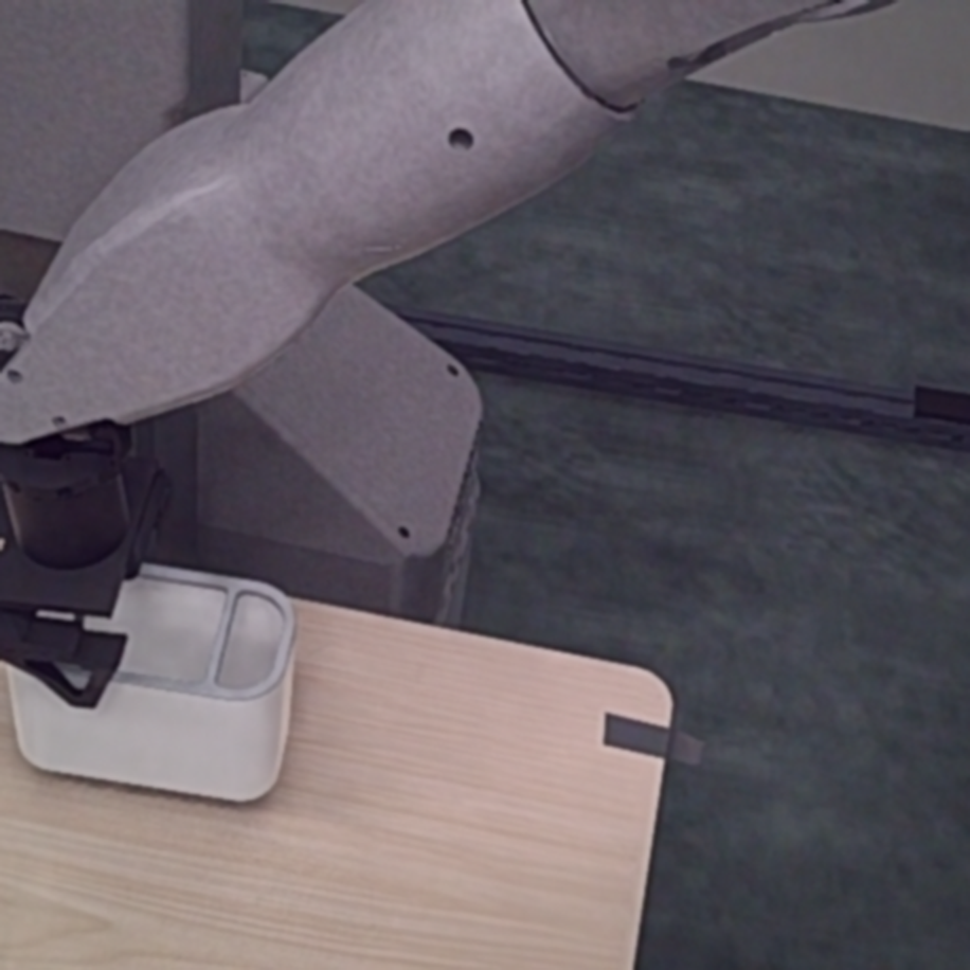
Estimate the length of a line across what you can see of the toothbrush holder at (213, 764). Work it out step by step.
Physical span ≈ 15.5 cm
Opposite edges: (19, 745), (289, 714)
Span in pixels = √((289 - 19)² + (745 - 714)²) = 272 px
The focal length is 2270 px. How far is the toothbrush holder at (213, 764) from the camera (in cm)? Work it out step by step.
Depth = focal length × physical span / span in pixels = 2270 × 15.5 / 272 = 129.4 cm
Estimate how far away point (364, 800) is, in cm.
130.2
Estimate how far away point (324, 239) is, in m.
0.948
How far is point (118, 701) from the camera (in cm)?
120.3
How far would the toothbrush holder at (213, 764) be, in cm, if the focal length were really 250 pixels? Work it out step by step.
Depth = focal length × physical span / span in pixels = 250 × 15.5 / 272 = 14.2 cm
